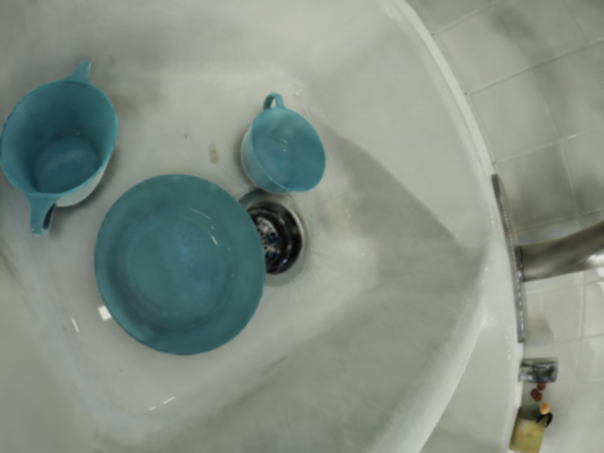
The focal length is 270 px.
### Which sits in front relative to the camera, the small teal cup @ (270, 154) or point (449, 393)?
Point (449, 393)

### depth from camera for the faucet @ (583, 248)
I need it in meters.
~0.182 meters

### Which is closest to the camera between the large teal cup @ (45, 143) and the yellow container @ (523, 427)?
The large teal cup

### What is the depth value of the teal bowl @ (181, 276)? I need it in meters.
~0.226 meters

